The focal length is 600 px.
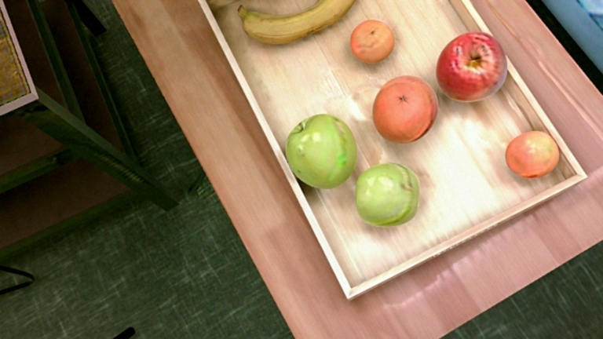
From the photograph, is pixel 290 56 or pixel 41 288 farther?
pixel 41 288

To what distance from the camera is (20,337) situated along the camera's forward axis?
3.868 ft

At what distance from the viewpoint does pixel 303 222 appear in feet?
2.274

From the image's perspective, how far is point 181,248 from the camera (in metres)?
1.196

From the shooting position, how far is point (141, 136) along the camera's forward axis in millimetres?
1271

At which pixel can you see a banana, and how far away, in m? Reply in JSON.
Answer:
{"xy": [297, 27], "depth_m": 0.721}

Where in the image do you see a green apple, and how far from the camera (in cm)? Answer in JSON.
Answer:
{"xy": [327, 151], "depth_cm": 63.0}

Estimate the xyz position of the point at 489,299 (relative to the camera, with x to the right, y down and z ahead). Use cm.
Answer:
(20.5, 14.1, 64.9)

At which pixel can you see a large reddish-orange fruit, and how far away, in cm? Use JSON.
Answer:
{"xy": [403, 108], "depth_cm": 64.1}

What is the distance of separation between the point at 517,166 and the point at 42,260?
3.180 ft

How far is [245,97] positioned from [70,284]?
2.237ft

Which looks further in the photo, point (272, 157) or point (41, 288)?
point (41, 288)

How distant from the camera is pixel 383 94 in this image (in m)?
0.656

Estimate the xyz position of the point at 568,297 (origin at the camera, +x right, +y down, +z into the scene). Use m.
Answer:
(0.492, 0.235, 1.097)

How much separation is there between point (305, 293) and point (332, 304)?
3.3 cm

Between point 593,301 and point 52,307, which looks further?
point 52,307

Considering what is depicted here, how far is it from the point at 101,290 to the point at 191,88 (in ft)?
2.005

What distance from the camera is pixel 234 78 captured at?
29.63 inches

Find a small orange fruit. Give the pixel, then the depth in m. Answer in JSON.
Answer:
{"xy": [365, 37], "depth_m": 0.702}

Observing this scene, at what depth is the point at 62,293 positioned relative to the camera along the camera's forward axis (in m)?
1.195

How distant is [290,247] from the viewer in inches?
27.03

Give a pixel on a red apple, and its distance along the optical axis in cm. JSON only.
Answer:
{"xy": [472, 64], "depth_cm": 64.9}
